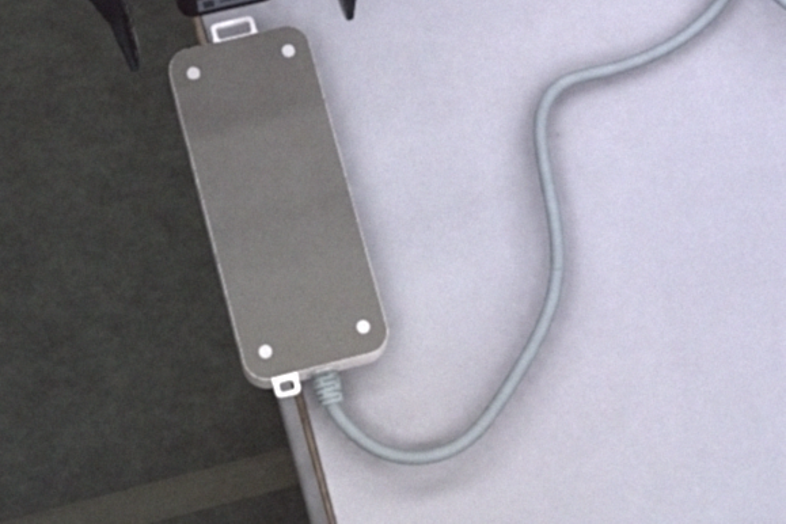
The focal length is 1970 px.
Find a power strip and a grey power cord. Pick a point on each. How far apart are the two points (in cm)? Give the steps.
Power strip: at (327, 308), depth: about 92.1 cm
Grey power cord: at (352, 431), depth: about 91.6 cm
Offset across the image: about 5.8 cm
Depth offset = 92.1 - 91.6 = 0.5 cm
Distance = sqrt(offset across the image^2 + depth offset^2) = sqrt(5.8^2 + 0.5^2) = 5.8 cm
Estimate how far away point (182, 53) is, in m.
0.948
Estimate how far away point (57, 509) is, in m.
1.549
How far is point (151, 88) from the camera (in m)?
1.640
